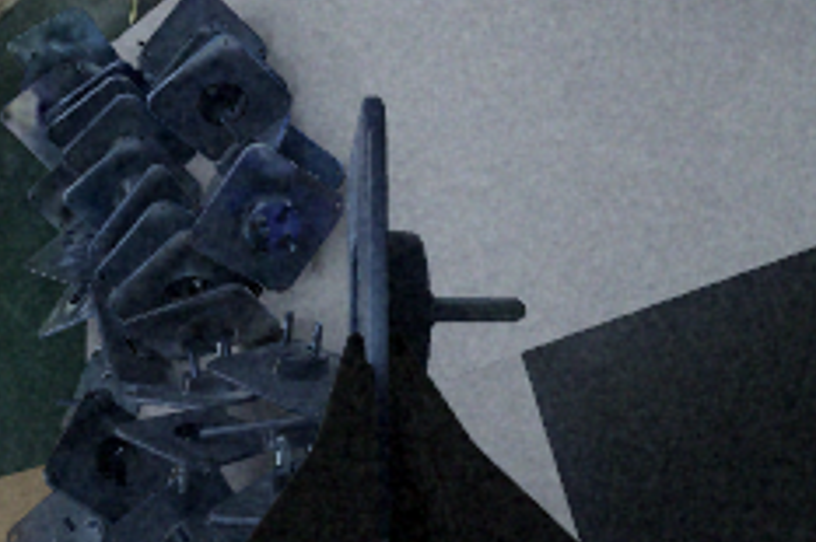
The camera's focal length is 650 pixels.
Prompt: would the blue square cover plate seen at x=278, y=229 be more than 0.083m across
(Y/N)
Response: N

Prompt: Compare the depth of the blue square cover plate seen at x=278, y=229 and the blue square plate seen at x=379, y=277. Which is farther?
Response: the blue square cover plate

